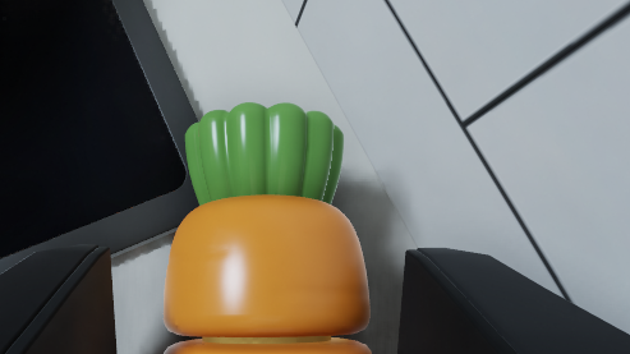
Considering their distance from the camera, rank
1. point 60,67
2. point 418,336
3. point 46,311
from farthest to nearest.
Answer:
1. point 60,67
2. point 418,336
3. point 46,311

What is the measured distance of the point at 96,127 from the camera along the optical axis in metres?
0.10

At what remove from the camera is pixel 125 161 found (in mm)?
98

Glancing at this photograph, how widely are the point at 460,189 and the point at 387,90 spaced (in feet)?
0.09

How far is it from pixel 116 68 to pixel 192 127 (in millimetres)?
35

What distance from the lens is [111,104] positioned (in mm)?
101

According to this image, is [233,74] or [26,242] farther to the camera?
[233,74]

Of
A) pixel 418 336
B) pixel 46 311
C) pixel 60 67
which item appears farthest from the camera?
pixel 60 67

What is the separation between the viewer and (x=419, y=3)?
83 millimetres

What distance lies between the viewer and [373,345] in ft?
0.34

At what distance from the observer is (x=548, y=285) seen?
8.3 cm

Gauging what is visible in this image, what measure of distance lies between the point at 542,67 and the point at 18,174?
9.9 cm

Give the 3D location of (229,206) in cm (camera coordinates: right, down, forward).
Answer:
(-1.4, 0.5, 7.3)

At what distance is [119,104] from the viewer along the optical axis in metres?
0.10

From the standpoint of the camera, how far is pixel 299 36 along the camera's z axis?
125mm

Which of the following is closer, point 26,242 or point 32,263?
point 32,263

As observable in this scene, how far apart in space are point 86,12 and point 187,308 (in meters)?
0.08

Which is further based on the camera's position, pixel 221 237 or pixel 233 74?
pixel 233 74

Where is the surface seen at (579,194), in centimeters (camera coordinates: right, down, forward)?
(3.7, 0.2, 7.1)

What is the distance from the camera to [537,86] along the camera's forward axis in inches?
2.74

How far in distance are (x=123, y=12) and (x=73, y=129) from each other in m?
0.03

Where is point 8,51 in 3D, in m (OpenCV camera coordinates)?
(-0.072, -0.029, 0.098)

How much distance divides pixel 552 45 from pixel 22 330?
7.6cm
